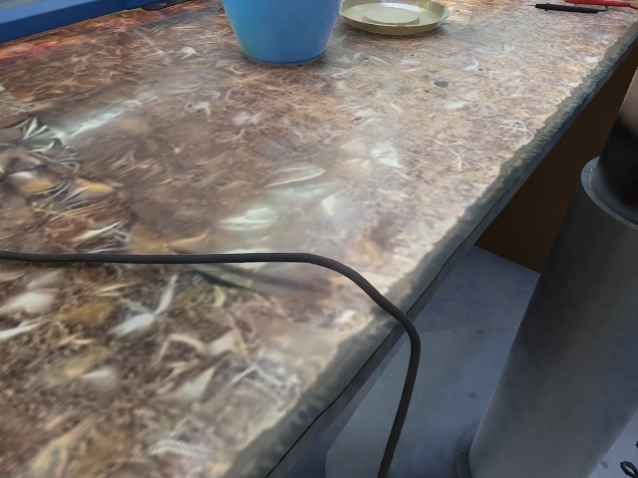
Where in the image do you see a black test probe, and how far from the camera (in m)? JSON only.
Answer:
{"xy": [537, 5], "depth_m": 0.747}

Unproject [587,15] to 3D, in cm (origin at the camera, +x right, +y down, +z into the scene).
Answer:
(38.9, -32.4, 73.9)

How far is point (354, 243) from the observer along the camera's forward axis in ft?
1.110

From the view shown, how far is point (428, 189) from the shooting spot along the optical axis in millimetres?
388

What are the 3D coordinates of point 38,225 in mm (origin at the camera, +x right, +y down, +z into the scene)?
(-191, -9, 348)

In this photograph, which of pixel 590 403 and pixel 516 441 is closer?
pixel 590 403

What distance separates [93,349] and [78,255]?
0.070 metres

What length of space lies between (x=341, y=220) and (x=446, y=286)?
1422mm

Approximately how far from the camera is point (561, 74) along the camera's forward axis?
56.8 cm

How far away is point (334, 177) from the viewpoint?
1.310 feet

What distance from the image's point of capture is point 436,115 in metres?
0.486

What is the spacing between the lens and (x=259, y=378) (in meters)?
0.256

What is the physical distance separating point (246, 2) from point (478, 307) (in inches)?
53.01

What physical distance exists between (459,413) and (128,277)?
0.763m

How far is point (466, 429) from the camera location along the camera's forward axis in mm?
891

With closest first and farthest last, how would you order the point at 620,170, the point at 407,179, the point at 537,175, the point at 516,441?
the point at 407,179, the point at 620,170, the point at 516,441, the point at 537,175

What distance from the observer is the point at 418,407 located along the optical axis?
922mm

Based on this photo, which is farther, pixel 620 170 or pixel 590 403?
pixel 590 403
